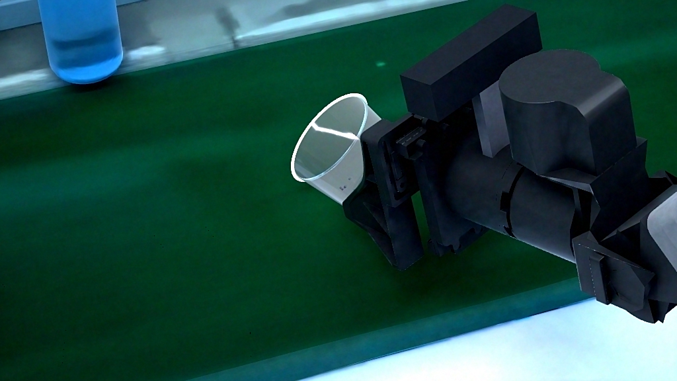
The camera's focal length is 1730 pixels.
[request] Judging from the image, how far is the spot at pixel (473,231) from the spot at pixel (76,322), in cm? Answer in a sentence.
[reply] In the real scene, the spot at pixel (473,231) and the spot at pixel (76,322) are separated by 26.1 cm, point to point.
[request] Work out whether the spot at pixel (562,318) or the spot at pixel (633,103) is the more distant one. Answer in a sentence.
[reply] Of the pair the spot at pixel (562,318) and the spot at pixel (633,103), the one farther out is the spot at pixel (633,103).
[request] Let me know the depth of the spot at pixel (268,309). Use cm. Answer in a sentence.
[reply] The estimated depth of the spot at pixel (268,309) from the camera is 111.6 cm.
